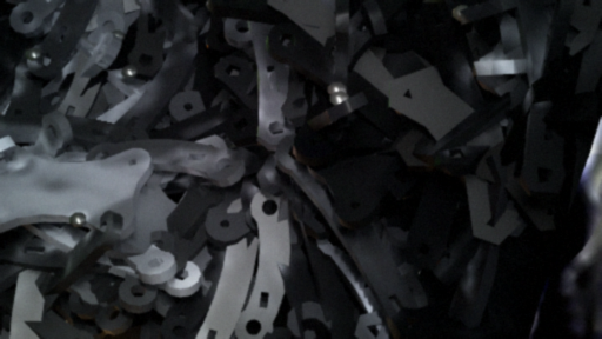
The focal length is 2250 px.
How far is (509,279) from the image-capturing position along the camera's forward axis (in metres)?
0.503

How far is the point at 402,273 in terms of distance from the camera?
0.541 meters

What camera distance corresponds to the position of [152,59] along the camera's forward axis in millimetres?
605

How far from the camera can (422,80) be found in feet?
1.644

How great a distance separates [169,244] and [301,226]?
35 millimetres

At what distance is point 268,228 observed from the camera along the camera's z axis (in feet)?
1.835

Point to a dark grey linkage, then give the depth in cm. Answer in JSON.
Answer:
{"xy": [218, 233], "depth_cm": 56.3}

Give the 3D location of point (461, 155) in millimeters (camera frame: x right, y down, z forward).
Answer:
(36, -3, 499)

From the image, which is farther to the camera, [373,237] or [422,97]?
[373,237]

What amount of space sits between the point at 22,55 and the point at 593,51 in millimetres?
194

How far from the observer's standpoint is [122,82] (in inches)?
23.77

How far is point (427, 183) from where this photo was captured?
506 millimetres

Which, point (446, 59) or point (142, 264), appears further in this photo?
point (142, 264)

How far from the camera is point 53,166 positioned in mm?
574

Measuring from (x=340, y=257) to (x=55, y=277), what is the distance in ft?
0.250

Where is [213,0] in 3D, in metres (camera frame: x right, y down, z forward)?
(-0.021, -0.041, 0.541)

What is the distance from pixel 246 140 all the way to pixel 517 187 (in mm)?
85

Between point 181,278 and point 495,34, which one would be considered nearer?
point 495,34
